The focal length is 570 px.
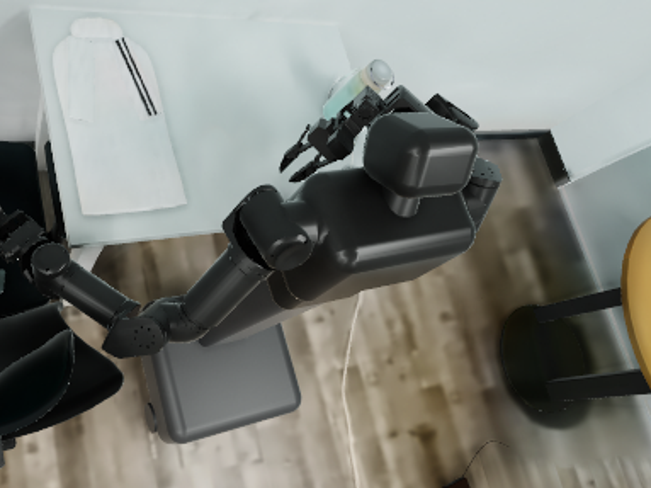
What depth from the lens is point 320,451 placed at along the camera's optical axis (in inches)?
84.19

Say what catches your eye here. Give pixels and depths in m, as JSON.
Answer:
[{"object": "white cloth", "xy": [113, 67], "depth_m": 1.327}]

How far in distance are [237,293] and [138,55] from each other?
2.438ft

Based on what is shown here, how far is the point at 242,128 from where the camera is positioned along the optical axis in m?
1.490

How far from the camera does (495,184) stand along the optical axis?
119.7 centimetres

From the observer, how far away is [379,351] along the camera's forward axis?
2422mm

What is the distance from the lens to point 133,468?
1767 millimetres

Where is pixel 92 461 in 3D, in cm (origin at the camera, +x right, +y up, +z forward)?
(-73.8, -69.8, 170.7)

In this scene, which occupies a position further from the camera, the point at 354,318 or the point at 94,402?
the point at 354,318

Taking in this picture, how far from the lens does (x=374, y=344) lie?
242.0 centimetres

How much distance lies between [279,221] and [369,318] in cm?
154.8

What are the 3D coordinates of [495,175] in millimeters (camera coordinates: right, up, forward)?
(323, 132, 1214)

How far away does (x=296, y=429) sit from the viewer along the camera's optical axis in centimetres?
211.6

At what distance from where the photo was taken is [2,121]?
1.687 m

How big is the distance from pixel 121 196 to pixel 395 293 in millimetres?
1557

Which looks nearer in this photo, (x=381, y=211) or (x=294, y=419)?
(x=381, y=211)

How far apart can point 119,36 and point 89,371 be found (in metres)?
0.838

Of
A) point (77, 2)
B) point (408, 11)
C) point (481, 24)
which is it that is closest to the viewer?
point (77, 2)
